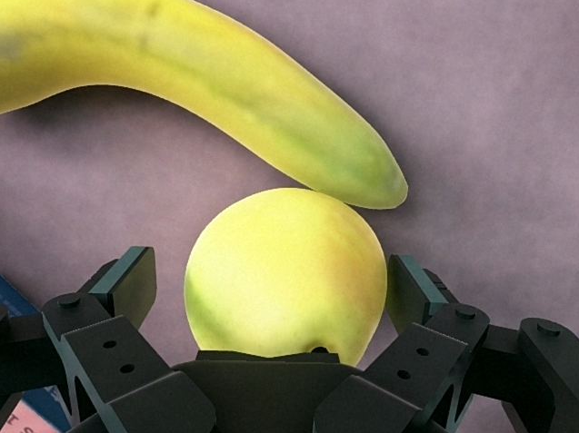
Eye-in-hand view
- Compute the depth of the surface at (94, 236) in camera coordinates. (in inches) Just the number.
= 7.5
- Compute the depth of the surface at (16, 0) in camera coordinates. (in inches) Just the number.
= 5.2
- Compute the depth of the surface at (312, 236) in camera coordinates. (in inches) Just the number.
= 4.9
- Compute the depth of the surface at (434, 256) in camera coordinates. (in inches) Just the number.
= 7.5
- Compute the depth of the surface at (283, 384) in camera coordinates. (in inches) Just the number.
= 3.1
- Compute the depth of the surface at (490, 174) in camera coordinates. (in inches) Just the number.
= 7.1
